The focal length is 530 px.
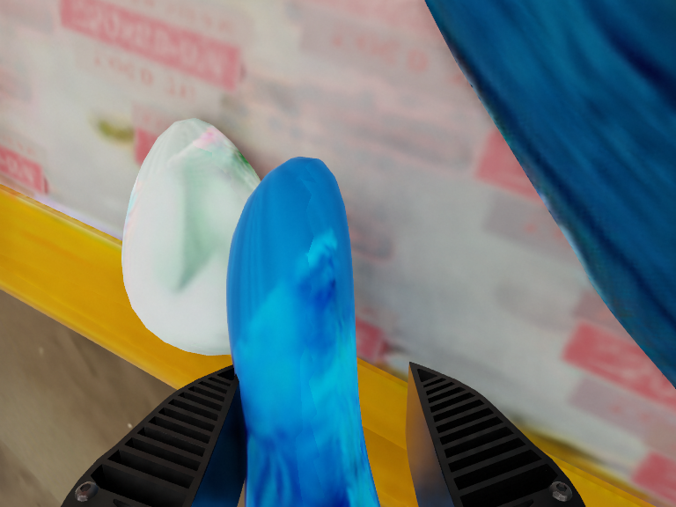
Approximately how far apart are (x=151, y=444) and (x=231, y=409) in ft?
0.059

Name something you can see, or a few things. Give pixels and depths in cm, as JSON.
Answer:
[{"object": "bright blue yarn skein", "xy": [288, 307], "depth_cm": 10.6}]

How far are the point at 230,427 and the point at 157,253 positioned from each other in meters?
0.067

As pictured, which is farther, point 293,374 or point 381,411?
point 381,411

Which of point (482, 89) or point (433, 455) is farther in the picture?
point (482, 89)

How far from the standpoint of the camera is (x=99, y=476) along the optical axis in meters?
0.102

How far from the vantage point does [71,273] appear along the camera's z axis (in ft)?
0.771

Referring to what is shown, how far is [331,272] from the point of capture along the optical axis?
10.6 centimetres

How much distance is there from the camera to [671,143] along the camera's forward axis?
10.8cm

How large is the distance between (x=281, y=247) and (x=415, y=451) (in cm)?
6.0

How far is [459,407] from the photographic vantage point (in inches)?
4.61

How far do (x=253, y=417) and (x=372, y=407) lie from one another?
0.070m

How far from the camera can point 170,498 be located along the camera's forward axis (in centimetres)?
9.7

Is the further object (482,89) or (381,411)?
(381,411)

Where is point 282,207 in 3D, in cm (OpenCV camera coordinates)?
(-1.2, -1.0, 11.1)

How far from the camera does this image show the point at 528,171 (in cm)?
13.1

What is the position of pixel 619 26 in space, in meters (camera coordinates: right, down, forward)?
(0.055, -0.044, 0.103)

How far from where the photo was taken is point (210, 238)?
0.531ft
